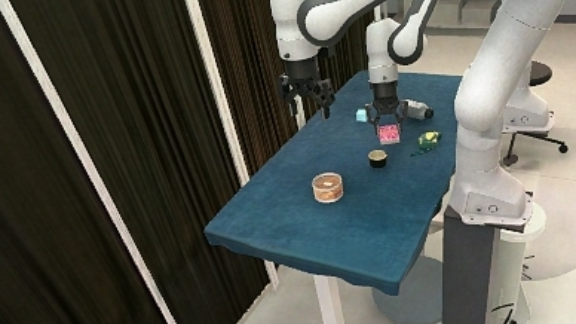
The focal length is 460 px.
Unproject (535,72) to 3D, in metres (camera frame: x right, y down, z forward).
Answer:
(1.386, -0.505, 2.457)

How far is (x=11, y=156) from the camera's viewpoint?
105.2 centimetres

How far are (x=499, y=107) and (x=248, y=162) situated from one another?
3.523ft

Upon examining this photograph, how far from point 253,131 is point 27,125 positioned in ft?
2.90

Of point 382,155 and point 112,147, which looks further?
point 382,155

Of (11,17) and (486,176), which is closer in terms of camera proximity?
(11,17)

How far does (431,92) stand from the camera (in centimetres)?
184.3

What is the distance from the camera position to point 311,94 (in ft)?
3.64

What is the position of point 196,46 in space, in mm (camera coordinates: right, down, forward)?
(-271, -351, 1503)

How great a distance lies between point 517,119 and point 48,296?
144.5 cm

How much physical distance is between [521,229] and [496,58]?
1.462ft

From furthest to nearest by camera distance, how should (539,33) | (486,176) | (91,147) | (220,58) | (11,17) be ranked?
(220,58)
(91,147)
(486,176)
(11,17)
(539,33)

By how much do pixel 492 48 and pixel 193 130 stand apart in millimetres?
941

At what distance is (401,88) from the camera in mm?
1924

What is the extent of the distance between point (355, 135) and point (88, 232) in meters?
0.90

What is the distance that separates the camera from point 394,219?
4.065 ft

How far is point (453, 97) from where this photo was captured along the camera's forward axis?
1777 millimetres

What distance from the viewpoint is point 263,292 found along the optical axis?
200.6 cm

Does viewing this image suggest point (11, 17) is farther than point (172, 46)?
No

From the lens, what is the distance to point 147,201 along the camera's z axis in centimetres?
140.3

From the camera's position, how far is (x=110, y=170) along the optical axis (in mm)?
1288

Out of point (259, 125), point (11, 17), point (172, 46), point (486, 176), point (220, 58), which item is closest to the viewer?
point (11, 17)

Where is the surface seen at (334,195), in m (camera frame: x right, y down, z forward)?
(0.141, 0.099, 1.346)
